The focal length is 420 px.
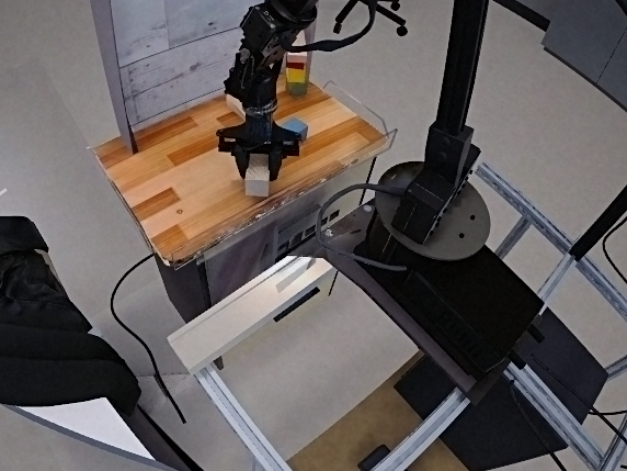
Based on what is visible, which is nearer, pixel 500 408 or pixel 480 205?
pixel 480 205

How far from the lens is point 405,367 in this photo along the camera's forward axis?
2.701ft

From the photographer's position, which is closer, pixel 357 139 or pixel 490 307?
pixel 490 307

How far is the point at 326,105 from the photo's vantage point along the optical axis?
0.69 metres

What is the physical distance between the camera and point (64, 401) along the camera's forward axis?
384mm

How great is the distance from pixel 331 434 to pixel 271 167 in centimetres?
50.9

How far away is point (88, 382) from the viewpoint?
391 millimetres

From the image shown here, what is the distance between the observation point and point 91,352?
408 mm

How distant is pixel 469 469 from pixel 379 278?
53.9 centimetres

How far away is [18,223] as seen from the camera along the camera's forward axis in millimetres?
470

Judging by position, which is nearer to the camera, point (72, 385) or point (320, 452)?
point (72, 385)

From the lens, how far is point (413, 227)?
1.126ft

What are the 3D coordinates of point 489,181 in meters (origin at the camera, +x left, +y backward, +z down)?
(-0.284, -0.636, -0.087)

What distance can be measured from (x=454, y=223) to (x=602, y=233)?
0.27 metres

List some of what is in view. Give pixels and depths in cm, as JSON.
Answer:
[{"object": "black jacket", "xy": [20, 351], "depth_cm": 38.6}]

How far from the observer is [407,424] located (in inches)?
29.61

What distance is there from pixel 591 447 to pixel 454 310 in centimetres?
28.4

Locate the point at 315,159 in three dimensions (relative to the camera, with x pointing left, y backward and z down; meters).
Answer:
(-0.003, -0.612, -0.111)
